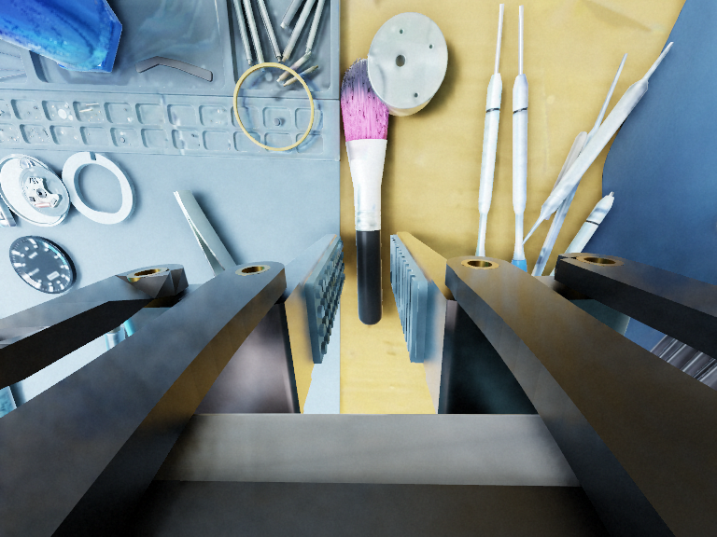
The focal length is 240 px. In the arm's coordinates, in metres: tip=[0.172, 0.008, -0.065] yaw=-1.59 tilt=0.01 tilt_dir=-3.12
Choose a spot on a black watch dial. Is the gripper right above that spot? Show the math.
Black watch dial: pixel (56, 273)
Where the gripper would land: (367, 253)
Offset right in the image ≈ -0.166 m
Offset up in the image ≈ -0.006 m
Image right, in the arm's axes = (cos(yaw), sin(yaw)) = (cos(-1.59), sin(-1.59)) = (-0.019, -1.000)
Image up, in the arm's axes = (-sin(yaw), cos(yaw)) = (1.000, -0.019)
Move = offset right × image right + offset up × image up = -0.166 × (-0.019, -1.000) + (-0.006) × (1.000, -0.019) = (-0.003, 0.166) m
Target = tip + move = (0.172, 0.008) + (-0.003, 0.166) = (0.169, 0.174) m
Distance to move = √((-0.003)² + 0.166²) = 0.166 m
Lined up (within 0.02 m)? 0.166 ≥ 0.02, so no
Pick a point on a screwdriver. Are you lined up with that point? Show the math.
Screwdriver: pixel (520, 138)
Where the gripper would land: (367, 253)
Offset right in the image ≈ 0.064 m
Offset up in the image ≈ 0.048 m
Image right, in the arm's axes = (cos(yaw), sin(yaw)) = (cos(-1.59), sin(-1.59)) = (-0.019, -1.000)
Image up, in the arm's axes = (-sin(yaw), cos(yaw)) = (1.000, -0.019)
Move = offset right × image right + offset up × image up = 0.064 × (-0.019, -1.000) + 0.048 × (1.000, -0.019) = (0.047, -0.065) m
Target = tip + move = (0.172, 0.008) + (0.047, -0.065) = (0.219, -0.057) m
Distance to move = √(0.047² + (-0.065)²) = 0.080 m
Lined up (within 0.02 m)? 0.080 ≥ 0.02, so no
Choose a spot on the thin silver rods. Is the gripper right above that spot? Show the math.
Thin silver rods: pixel (261, 3)
Where the gripper would land: (367, 253)
Offset right in the image ≈ -0.037 m
Offset up in the image ≈ 0.097 m
Image right, in the arm's axes = (cos(yaw), sin(yaw)) = (cos(-1.59), sin(-1.59)) = (-0.019, -1.000)
Image up, in the arm's axes = (-sin(yaw), cos(yaw)) = (1.000, -0.019)
Move = offset right × image right + offset up × image up = -0.037 × (-0.019, -1.000) + 0.097 × (1.000, -0.019) = (0.098, 0.035) m
Target = tip + move = (0.172, 0.008) + (0.098, 0.035) = (0.270, 0.043) m
Distance to move = √(0.098² + 0.035²) = 0.104 m
Lined up (within 0.02 m)? 0.104 ≥ 0.02, so no
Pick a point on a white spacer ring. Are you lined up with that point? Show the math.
White spacer ring: pixel (81, 204)
Where the gripper would land: (367, 253)
Offset right in the image ≈ -0.137 m
Offset up in the image ≈ 0.028 m
Image right, in the arm's axes = (cos(yaw), sin(yaw)) = (cos(-1.59), sin(-1.59)) = (-0.019, -1.000)
Image up, in the arm's axes = (-sin(yaw), cos(yaw)) = (1.000, -0.019)
Move = offset right × image right + offset up × image up = -0.137 × (-0.019, -1.000) + 0.028 × (1.000, -0.019) = (0.031, 0.136) m
Target = tip + move = (0.172, 0.008) + (0.031, 0.136) = (0.203, 0.144) m
Distance to move = √(0.031² + 0.136²) = 0.139 m
Lined up (within 0.02 m)? 0.139 ≥ 0.02, so no
